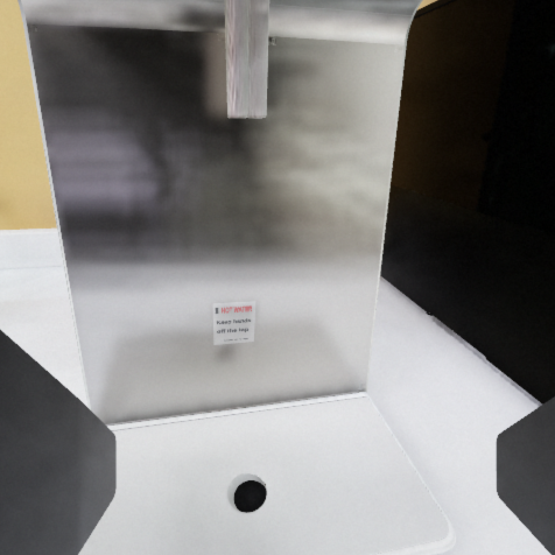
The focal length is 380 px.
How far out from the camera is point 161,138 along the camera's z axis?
0.580 feet

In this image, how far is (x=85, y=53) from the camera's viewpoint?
15.6 centimetres

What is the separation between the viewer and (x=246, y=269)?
0.213 m

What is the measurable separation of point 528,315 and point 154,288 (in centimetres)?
27.2

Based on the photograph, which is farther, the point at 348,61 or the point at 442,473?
the point at 442,473

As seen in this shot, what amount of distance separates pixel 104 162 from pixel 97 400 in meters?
0.139

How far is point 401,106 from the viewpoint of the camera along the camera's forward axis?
0.422 metres

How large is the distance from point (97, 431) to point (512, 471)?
74mm

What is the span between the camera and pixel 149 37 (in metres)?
0.159

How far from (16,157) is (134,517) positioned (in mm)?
500

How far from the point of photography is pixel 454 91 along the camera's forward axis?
0.338m

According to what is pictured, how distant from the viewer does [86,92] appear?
162mm

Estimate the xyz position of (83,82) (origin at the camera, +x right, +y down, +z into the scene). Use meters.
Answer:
(-0.088, -0.089, 0.161)

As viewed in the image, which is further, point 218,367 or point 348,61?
point 218,367

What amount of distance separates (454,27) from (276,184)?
0.900ft

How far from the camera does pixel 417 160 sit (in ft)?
1.323

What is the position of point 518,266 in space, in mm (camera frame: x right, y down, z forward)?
(186, -11, 295)

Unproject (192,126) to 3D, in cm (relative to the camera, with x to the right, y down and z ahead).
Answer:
(-4.2, -7.5, 17.8)

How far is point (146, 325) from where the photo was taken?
214 mm

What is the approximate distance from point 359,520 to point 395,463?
0.041 metres
